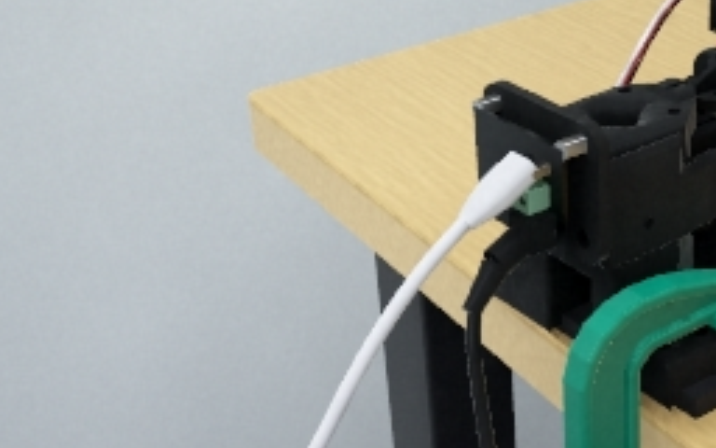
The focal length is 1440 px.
distance from point (4, 149) to the green clamp seen at (602, 446)? No need to be exact.
=> Looks like 20 in.
If I'm looking through this camera, how far away is the green clamp seen at (602, 446)? No need to be exact.
=> About 16 in from the camera.
Point (309, 71) — depth? No need to be exact.
=> Roughly 35 in from the viewpoint.
At what distance from the camera does point (4, 149) appear? No need to be exact.
=> Around 32 in.
Could you estimate how far point (641, 26) is from the camera? No need to be exact.
=> Its depth is about 26 in.
Report the depth difference of point (314, 413) with respect to point (686, 228). No need to be exact.
=> 23 in more distance.
Distance of point (619, 102) from the lens? No need to be exact.
=> Point (619, 102) sits about 16 in away.
Using depth, how far is point (641, 26) from point (686, 228)? No need to be exact.
=> My estimate is 11 in.
